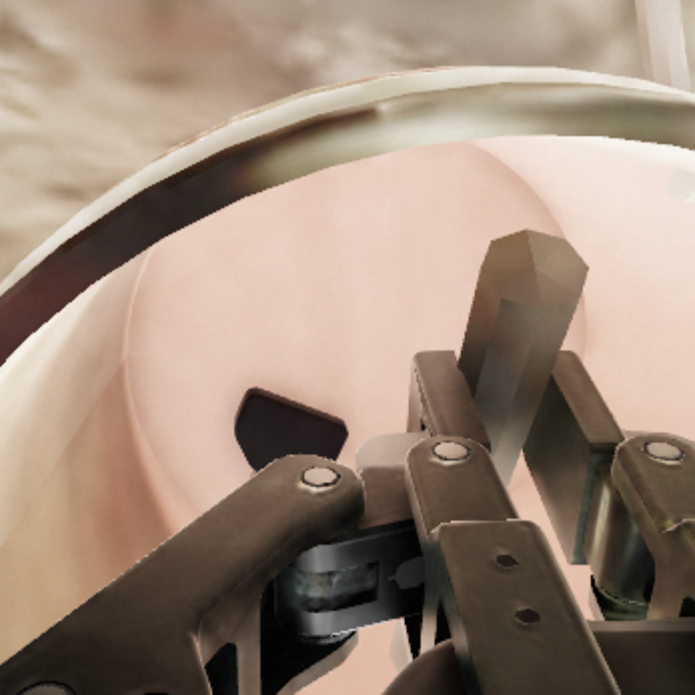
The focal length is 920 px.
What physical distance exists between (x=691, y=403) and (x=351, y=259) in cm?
11.8

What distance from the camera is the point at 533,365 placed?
0.144 m

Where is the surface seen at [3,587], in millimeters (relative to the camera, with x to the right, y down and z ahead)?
(-76, 53, 196)

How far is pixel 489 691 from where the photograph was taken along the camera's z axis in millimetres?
77

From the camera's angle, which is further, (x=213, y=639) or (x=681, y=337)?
(x=681, y=337)

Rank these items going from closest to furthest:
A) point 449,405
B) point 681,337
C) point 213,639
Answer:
point 213,639, point 449,405, point 681,337

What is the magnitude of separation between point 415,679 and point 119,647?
2.9cm

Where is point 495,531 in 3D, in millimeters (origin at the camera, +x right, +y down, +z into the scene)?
(16, 20, 99)

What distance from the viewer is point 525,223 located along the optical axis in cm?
32.3

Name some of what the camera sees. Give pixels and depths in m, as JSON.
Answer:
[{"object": "dark metal bar", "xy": [515, 295], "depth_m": 0.134}]

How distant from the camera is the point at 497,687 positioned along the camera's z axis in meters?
0.077

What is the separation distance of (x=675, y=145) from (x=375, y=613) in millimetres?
71

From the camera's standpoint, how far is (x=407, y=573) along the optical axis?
0.396ft

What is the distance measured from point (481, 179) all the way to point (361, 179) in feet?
0.133

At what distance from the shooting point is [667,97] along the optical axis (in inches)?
4.76

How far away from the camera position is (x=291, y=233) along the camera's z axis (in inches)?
12.27

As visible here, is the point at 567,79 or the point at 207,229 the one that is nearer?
the point at 567,79

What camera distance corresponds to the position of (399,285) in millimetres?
323
